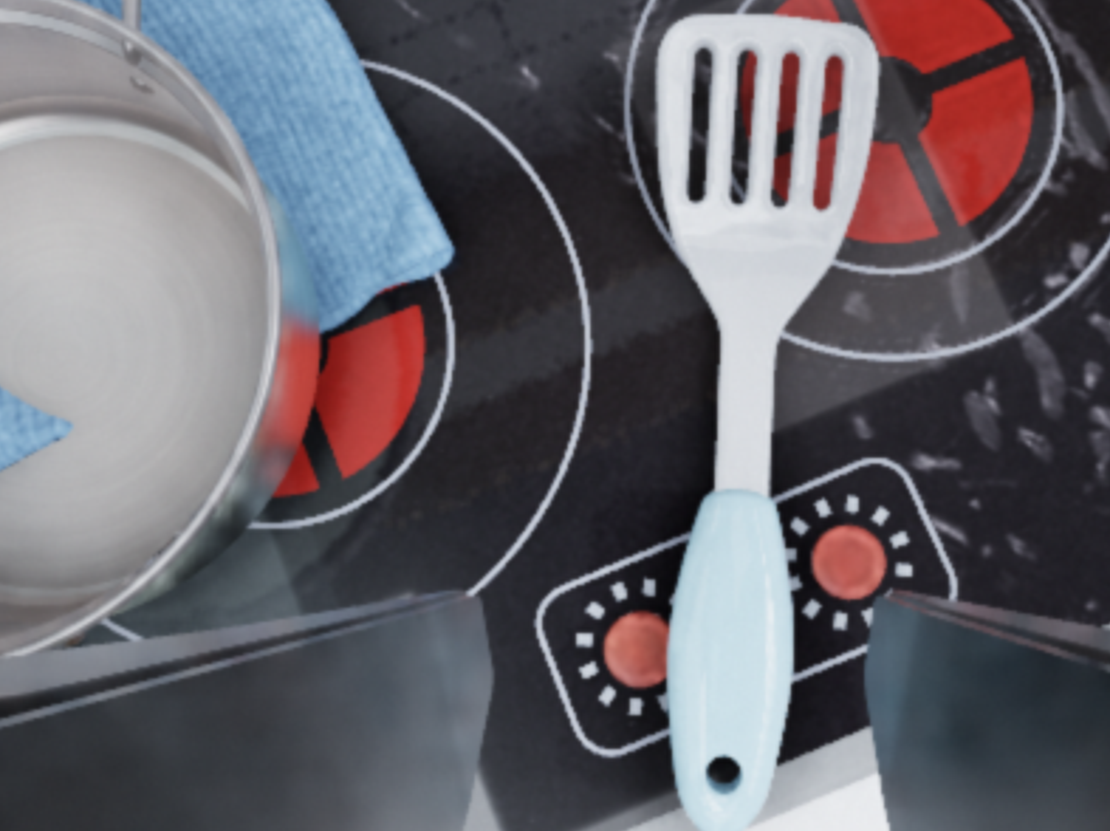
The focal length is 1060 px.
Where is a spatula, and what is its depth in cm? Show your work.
Location: (727, 710)
Endpoints: (766, 14), (766, 796)
Size in pixels = 796 - 14 = 782 px
Real size ≈ 12.2 cm
Depth = focal length × real size / size in pixels = 1060 × 12.2 / 782 = 16.5 cm
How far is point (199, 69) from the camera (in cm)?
18.5
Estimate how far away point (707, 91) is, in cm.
18.7
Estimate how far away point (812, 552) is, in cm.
17.6
